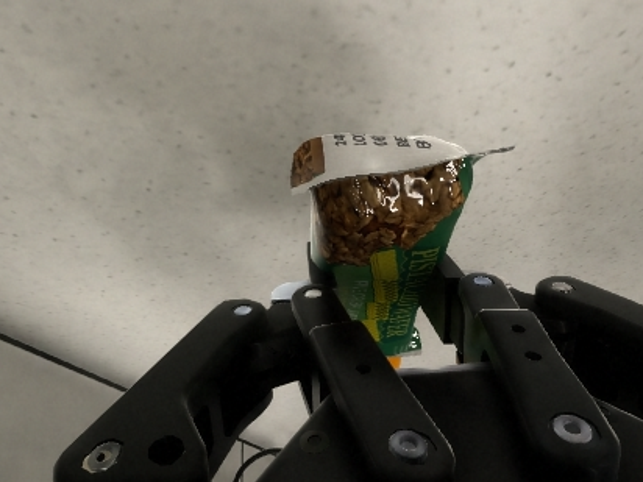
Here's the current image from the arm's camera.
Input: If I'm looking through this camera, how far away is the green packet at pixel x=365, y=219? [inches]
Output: 5 in.
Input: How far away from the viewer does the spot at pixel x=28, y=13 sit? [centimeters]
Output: 16 cm.
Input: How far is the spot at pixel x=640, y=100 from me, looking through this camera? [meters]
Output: 0.22 m.
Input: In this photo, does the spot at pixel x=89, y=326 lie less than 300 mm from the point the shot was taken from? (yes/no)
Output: No.
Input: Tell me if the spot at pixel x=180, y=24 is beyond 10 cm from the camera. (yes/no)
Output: Yes.
